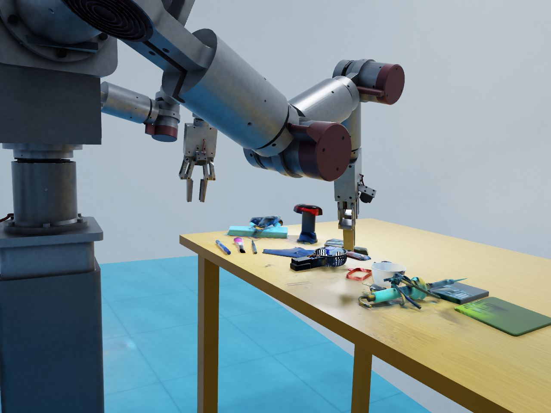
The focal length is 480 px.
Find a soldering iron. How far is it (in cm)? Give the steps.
Position in the image: (377, 296)
Endpoints: (367, 294), (426, 295)
Span in pixels = √((426 - 367)² + (295 - 294)²) = 59 px
Actual span ≈ 10.2 cm
Depth = focal length × actual span / span in pixels = 480 × 10.2 / 59 = 83.0 cm
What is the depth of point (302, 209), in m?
1.275
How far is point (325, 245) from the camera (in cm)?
120.8
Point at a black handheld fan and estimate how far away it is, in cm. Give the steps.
Position in the image: (300, 264)
Endpoints: (291, 261), (346, 255)
Span in pixels = √((346 - 291)² + (261 - 255)²) = 55 px
Actual span ≈ 12.3 cm
Depth = focal length × actual span / span in pixels = 480 × 12.3 / 55 = 107.3 cm
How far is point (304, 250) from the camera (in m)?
1.182
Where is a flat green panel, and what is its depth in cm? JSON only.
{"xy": [494, 312], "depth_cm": 78.8}
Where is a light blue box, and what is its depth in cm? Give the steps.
Position in the image: (232, 230)
Endpoints: (228, 229), (287, 233)
Span in pixels = √((287 - 228)² + (233 - 229)²) = 59 px
Actual span ≈ 16.8 cm
Depth = focal length × actual span / span in pixels = 480 × 16.8 / 59 = 136.7 cm
